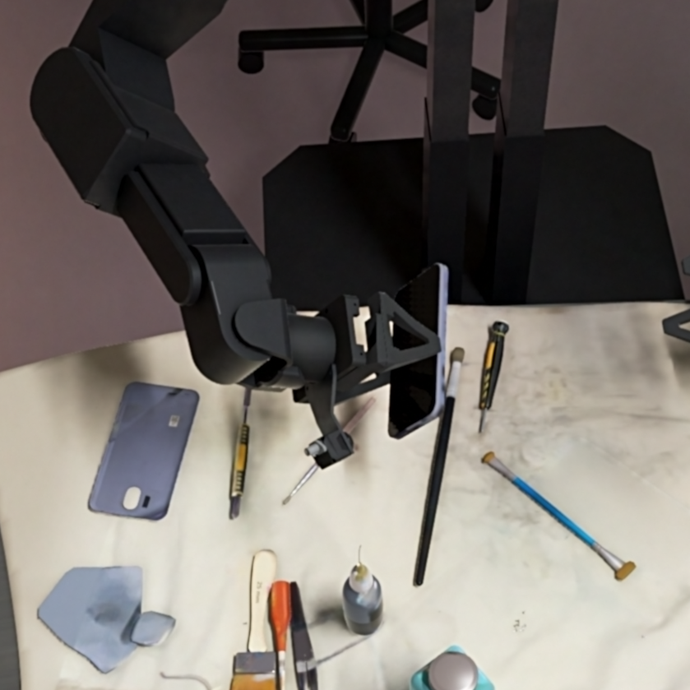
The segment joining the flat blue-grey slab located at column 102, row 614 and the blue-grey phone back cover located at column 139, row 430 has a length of twenty centimetres.
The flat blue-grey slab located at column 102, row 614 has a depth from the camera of one hundred thirty-two centimetres.
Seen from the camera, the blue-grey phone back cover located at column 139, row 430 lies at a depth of one hundred forty-four centimetres.
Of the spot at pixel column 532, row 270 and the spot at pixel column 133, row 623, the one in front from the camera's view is the spot at pixel column 133, row 623.
